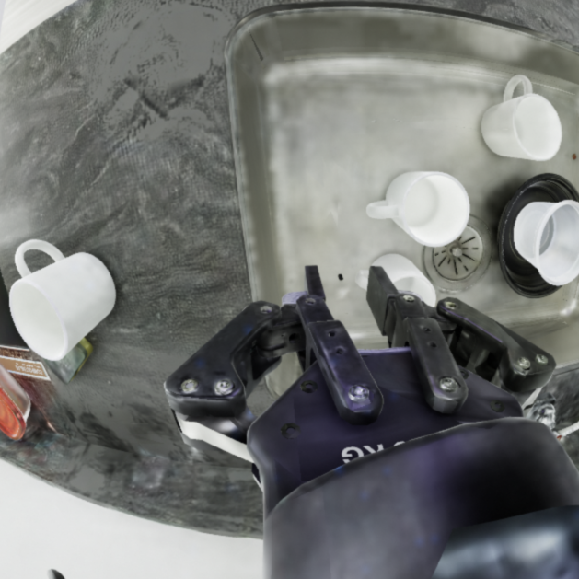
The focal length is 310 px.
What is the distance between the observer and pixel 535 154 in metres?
0.268

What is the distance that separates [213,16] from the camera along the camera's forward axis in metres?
0.180

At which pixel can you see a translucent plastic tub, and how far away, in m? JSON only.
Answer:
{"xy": [563, 230], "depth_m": 0.332}

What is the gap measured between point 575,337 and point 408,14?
500mm

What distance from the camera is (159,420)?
0.355 m

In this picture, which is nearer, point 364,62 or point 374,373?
point 374,373

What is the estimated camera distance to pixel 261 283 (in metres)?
0.307

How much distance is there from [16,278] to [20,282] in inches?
6.67

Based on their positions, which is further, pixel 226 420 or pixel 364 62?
pixel 364 62

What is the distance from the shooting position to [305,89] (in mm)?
322

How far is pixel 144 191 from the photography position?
0.244m

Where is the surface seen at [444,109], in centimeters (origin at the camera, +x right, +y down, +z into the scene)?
(19.8, -23.0, 31.5)

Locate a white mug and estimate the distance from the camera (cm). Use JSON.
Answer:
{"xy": [47, 312], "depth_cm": 25.0}

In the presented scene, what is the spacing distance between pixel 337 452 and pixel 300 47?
357 mm

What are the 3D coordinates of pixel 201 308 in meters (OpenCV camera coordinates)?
(-0.083, 0.018, 0.284)

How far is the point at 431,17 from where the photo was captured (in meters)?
0.176

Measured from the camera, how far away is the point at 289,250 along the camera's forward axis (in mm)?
403

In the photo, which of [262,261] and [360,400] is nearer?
[360,400]

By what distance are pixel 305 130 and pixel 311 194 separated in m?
0.082
